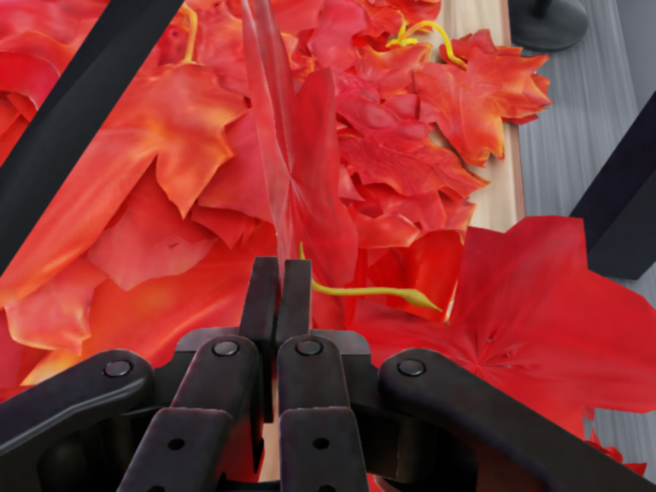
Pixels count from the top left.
> Which has the lower depth value, the point at [292, 119] or the red maple leaf at pixel [409, 163]? Use a full sentence.
Of the point at [292, 119] and the red maple leaf at pixel [409, 163], the camera is closer to the point at [292, 119].
> Between the point at [545, 359] and the red maple leaf at pixel [409, 163], how far is it? Measure in meters. Roughly is fine. Use a full sentence.
The vector from the red maple leaf at pixel [409, 163] to the point at [545, 359] has a length of 0.24m.
> I want to know how far the point at [545, 359] is from the camera. Measure in meters. Roughly is fine. Use a full sentence.
The distance between the camera and the point at [545, 359] comes out to 0.21m.
> Give the depth of the point at [92, 441] relative to the camera. Measure in meters. Roughly is fine. Use a full sentence.
The point at [92, 441] sits 0.13m from the camera.
> Please give distance of the point at [478, 45] from the point at [292, 119]. Measure in meters. Roughly is fine. Use a full sentence.
Measured in 3D, the distance from the point at [478, 45] to the point at [292, 119] is 0.36m.
